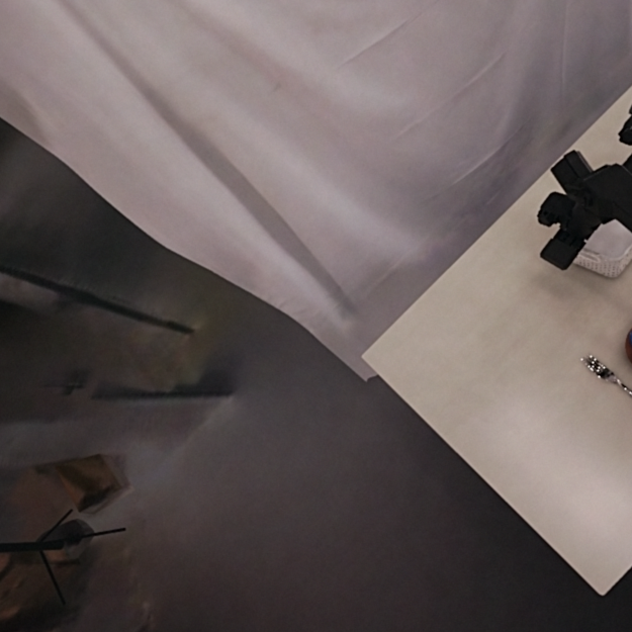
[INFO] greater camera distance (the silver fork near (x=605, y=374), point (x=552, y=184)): point (x=552, y=184)
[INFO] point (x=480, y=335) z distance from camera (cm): 106.6
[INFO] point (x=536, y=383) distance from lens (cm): 95.6
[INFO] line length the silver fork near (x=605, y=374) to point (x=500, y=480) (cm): 31.2
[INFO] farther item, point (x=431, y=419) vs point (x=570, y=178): point (x=431, y=419)
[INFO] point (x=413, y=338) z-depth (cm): 115.0
